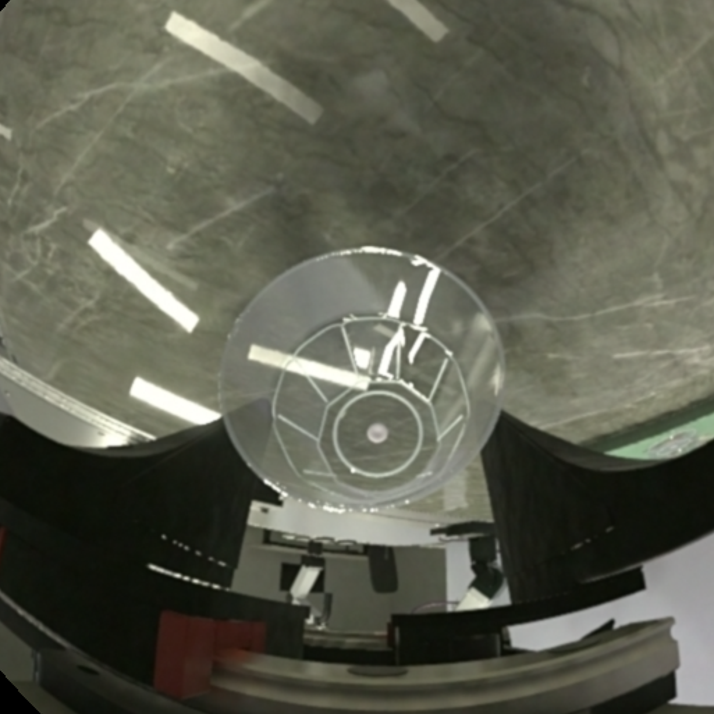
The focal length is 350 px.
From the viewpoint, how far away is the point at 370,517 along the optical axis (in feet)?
1.861

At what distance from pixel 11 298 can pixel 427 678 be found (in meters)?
0.273

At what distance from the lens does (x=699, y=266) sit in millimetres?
99

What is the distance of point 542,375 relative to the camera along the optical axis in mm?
177

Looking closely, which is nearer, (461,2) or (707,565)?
(461,2)

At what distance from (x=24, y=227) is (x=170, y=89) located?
0.113 m

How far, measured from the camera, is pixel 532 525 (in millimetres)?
79

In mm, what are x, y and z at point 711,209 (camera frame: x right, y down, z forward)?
(135, -56, 76)

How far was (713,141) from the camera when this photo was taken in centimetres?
5.6

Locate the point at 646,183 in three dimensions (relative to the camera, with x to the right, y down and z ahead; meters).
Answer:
(0.095, -0.057, 0.078)

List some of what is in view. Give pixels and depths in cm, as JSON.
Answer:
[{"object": "clear glass", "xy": [422, 390], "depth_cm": 17.1}]

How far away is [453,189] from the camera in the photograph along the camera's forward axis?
0.095 metres

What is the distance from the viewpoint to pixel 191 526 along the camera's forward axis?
0.272ft

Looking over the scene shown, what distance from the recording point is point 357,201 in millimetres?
102

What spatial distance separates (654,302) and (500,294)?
82 mm

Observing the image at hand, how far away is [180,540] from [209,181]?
0.106 metres

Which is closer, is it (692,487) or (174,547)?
(692,487)

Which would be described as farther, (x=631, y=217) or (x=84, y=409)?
(x=84, y=409)
